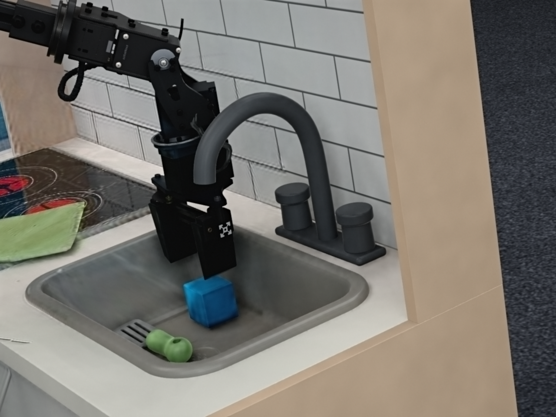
So how far away from us is the spatula at x=158, y=345 in this picture? Tell me briefly. 1.044 m or so.
is point x=478, y=150 further away than 0.7 m from cam
Yes or no? yes
Tell me the distance between the camera and point x=518, y=406. Tell me briefly. Depth: 1.827 m.
Which is further into the scene, point x=541, y=181 or the green cloth at x=48, y=232? Tell me briefly. Looks like point x=541, y=181.
Between the blue cube at x=205, y=303 and the spatula at x=158, y=345, what's the distance? Tell me briefly. It's about 0.055 m.
How far from the camera would you say point x=293, y=289 is? Tell me briefly. Roughly 1.042 m.
What's the distance between point x=541, y=314 and point x=437, y=264? Tell me briefly. About 1.214 m.
